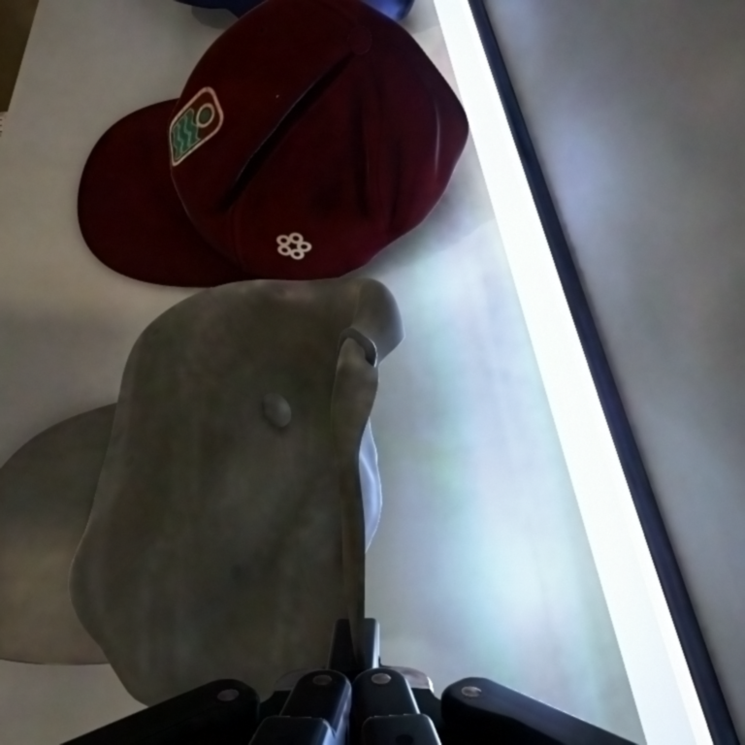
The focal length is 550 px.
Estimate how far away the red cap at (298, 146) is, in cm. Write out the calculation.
True size ≈ 24.2 cm
Edge pixels: (139, 281), (419, 45)
Size in the image = √((419 - 139)² + (281 - 45)²) = 366 px
Depth = focal length × true size / size in the image = 550 × 24.2 / 366 = 36.4 cm
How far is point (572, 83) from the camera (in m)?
0.332
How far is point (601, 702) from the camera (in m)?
0.290
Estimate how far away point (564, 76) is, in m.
0.341
